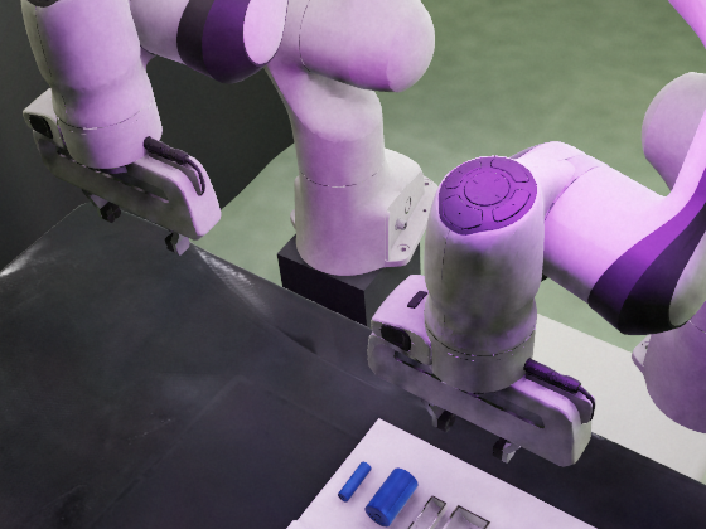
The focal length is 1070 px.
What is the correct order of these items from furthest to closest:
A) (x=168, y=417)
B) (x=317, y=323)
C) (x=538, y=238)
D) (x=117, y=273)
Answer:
(x=117, y=273) → (x=317, y=323) → (x=168, y=417) → (x=538, y=238)

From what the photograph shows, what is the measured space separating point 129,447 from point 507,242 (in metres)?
0.654

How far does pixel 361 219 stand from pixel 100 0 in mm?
570

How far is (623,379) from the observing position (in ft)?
6.207

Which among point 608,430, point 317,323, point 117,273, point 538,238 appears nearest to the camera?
point 538,238

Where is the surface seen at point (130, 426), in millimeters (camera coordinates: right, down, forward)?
(-264, 192, 1257)

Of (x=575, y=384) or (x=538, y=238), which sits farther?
(x=575, y=384)

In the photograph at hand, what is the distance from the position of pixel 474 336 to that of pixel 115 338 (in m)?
0.677

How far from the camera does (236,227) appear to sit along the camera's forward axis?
2.579 meters

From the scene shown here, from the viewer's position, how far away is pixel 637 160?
264.4 cm

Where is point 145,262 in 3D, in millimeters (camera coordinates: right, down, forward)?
(-282, -3, 1451)

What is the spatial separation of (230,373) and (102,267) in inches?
10.73

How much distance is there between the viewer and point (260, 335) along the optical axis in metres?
1.344

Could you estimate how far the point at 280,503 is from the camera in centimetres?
116.9

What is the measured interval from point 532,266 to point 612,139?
79.75 inches

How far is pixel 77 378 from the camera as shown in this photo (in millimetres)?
1315

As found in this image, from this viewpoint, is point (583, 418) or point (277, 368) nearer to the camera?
point (583, 418)

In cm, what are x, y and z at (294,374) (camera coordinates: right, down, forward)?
(-7.1, 13.4, 129.6)

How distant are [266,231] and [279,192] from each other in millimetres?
140

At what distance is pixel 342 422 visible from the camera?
48.86 inches

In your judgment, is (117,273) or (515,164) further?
(117,273)

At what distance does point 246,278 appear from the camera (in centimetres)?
141.6

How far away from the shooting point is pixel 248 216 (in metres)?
2.604
